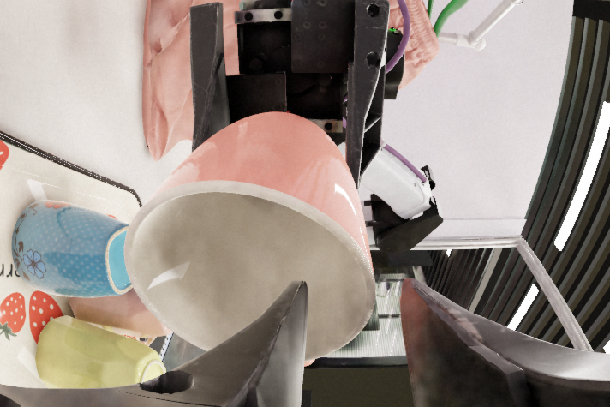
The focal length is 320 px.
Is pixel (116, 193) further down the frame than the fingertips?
no

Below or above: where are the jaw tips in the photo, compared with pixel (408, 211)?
below

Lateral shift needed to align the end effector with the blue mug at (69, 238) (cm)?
left: 19.5

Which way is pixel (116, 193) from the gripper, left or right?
left

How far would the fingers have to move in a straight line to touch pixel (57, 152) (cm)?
30.4

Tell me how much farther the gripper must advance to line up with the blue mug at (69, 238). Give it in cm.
4.9

